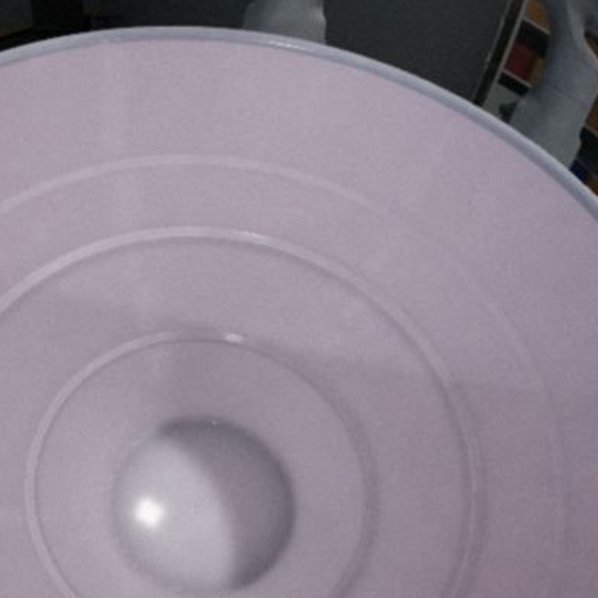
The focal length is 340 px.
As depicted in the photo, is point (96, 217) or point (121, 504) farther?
point (121, 504)

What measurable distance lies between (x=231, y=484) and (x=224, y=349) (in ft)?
0.169

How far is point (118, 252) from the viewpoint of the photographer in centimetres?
5.3

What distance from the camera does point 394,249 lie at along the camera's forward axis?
0.175ft

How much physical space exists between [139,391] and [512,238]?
0.088 metres

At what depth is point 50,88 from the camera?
30 millimetres

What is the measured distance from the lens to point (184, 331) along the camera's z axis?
0.247 ft

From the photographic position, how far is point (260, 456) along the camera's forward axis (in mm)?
107

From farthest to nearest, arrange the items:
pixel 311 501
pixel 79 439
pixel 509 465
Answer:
1. pixel 311 501
2. pixel 79 439
3. pixel 509 465

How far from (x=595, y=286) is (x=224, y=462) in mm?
109

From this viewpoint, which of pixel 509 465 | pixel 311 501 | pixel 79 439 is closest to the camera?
pixel 509 465

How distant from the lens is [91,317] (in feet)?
0.189

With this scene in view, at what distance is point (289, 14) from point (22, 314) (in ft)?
1.935

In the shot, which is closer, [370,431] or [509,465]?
[509,465]

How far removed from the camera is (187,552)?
8.0 centimetres

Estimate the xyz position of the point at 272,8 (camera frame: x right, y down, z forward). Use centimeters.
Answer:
(-2.4, -46.5, 40.8)

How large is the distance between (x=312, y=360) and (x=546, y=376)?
0.162ft

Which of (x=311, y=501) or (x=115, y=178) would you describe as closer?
(x=115, y=178)

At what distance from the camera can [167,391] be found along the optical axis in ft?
0.290

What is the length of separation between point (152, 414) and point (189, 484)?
26mm

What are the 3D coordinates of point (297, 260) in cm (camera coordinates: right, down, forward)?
(0.0, -0.7, 6.2)

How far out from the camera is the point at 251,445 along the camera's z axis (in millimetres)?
108

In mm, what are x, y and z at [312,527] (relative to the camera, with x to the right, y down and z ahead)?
(6, 61, 78)
